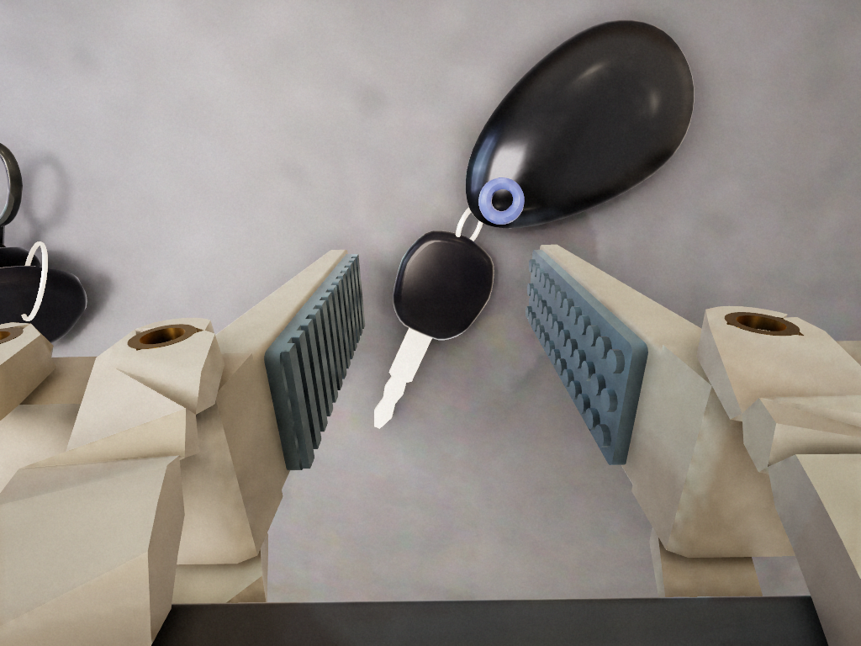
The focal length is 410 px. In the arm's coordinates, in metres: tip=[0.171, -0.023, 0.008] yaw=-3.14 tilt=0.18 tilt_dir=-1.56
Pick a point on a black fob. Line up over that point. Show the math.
Black fob: at (542, 152)
Going straight down, the gripper lands at: (443, 281)
Error right in the picture ≈ 0.025 m
Error up in the picture ≈ 0.033 m
Picture right, in the arm's axes = (cos(yaw), sin(yaw)) = (cos(-3.14), sin(-3.14)) = (-1.000, -0.002)
Picture up, in the arm's axes = (-sin(yaw), cos(yaw)) = (0.002, -1.000)
Move = error right × picture right + error up × picture up = 0.025 × (-1.000, -0.002) + 0.033 × (0.002, -1.000) = (-0.025, -0.033) m
New position = tip + move = (0.171, -0.023) + (-0.025, -0.033) = (0.146, -0.056) m
Distance to move = √((-0.025)² + (-0.033)²) = 0.041 m
Lined up already (within 0.02 m)? 0.041 ≥ 0.02, so no
